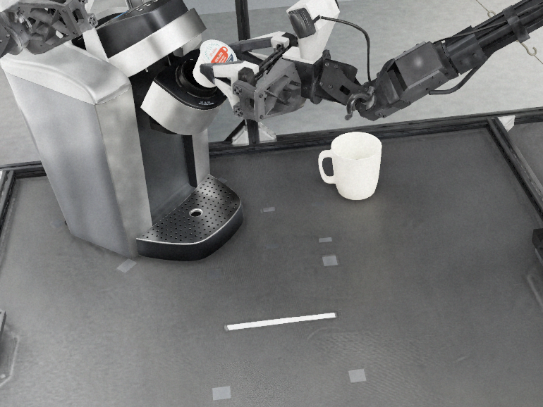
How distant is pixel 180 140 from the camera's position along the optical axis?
1.253 m

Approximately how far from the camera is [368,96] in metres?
0.916

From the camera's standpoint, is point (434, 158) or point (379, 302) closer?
point (379, 302)

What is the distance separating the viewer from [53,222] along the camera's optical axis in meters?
1.301

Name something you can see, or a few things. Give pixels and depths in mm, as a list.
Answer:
- white cup (355,178): 1260 mm

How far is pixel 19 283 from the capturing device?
1.191 metres

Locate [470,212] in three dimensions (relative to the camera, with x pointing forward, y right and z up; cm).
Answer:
(125.5, 31.0, -1.4)

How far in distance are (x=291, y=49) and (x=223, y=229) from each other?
344 mm

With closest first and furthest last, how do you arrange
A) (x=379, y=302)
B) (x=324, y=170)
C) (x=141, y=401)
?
(x=141, y=401)
(x=379, y=302)
(x=324, y=170)

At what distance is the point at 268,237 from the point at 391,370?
31.3cm

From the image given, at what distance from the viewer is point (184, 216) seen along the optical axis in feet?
4.060

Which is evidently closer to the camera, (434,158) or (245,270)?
(245,270)

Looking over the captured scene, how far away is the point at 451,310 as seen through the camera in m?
1.091

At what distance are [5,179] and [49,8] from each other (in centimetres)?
48.5

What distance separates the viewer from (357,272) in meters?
1.162

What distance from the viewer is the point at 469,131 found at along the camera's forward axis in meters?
1.436

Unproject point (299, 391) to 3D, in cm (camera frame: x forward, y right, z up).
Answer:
(100.0, 3.4, -23.2)

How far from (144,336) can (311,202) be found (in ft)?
1.191
